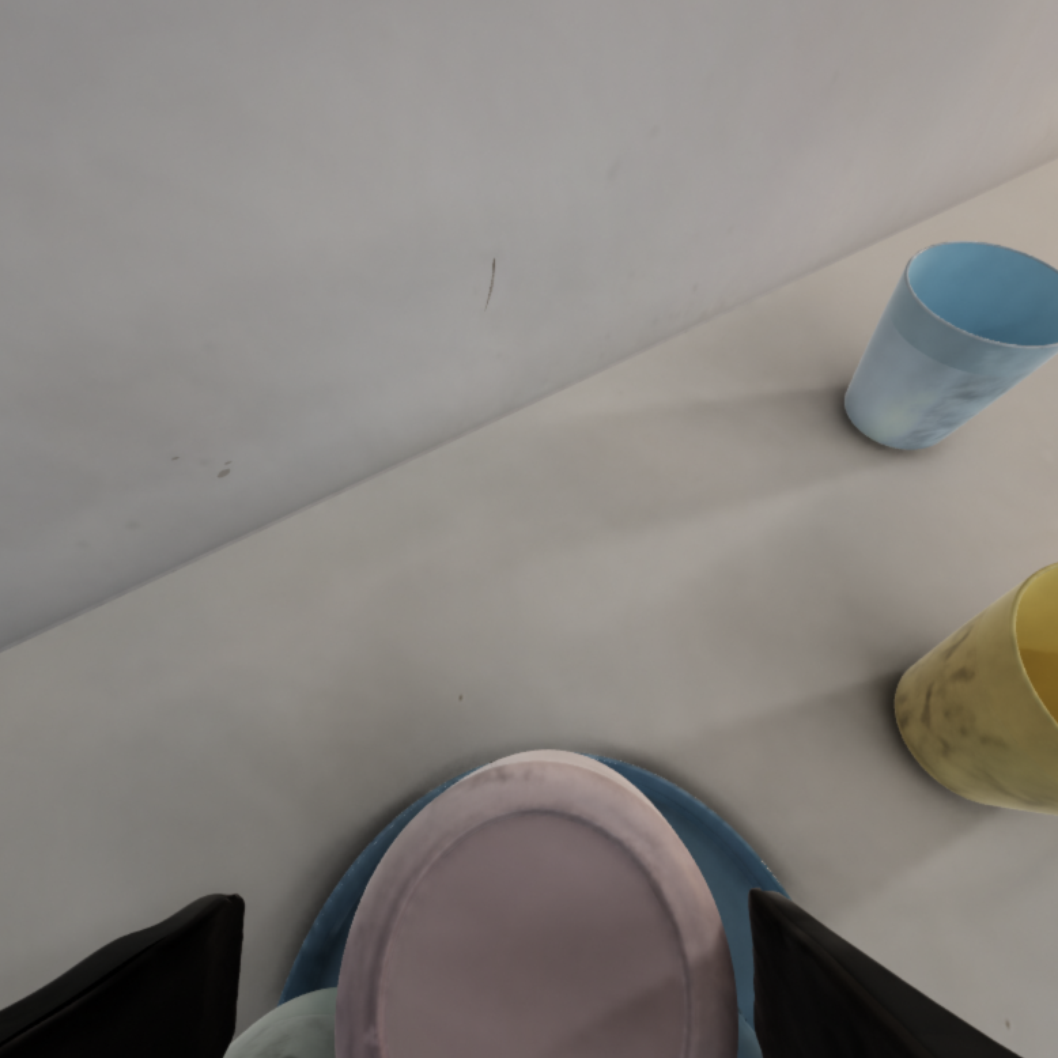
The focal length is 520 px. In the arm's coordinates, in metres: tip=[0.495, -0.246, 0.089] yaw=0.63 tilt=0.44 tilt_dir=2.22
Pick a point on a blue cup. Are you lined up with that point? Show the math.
Blue cup: at (1005, 324)
Where the gripper would land: (529, 881)
Error right in the picture: about 0.240 m
Error up in the picture: about 0.234 m
Picture right, in the arm's axes = (cos(yaw), sin(yaw)) = (cos(0.63), sin(0.63)) = (0.808, 0.589)
Picture up, in the arm's axes = (-sin(yaw), cos(yaw)) = (-0.589, 0.808)
Move = error right * picture right + error up * picture up = 0.240 * (0.808, 0.589) + 0.234 * (-0.589, 0.808) = (0.056, 0.330) m
New position = tip + move = (0.495, -0.246) + (0.056, 0.330) = (0.551, 0.084) m
Length of the move = sqrt(0.056^2 + 0.330^2) = 0.335 m
Lined up (within 0.02 m)? 0.335 >= 0.02, so no
